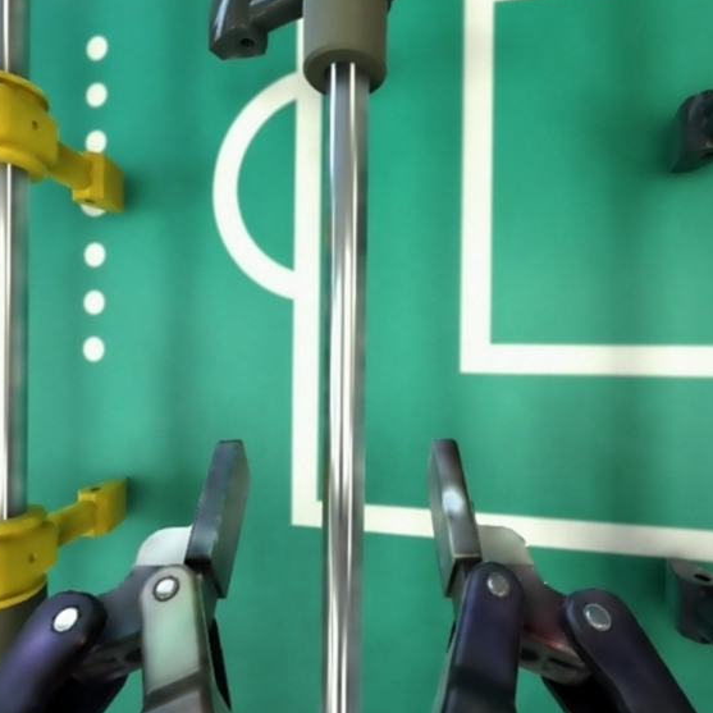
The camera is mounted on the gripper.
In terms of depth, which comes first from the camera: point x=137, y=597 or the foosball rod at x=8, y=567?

point x=137, y=597

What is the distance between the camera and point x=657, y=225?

21.3cm

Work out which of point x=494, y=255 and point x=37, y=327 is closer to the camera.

point x=494, y=255

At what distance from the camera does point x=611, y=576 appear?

21.6cm

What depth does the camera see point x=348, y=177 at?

15.5cm

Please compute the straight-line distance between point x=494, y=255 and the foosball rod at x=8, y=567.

25.7cm

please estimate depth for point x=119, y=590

9.6cm

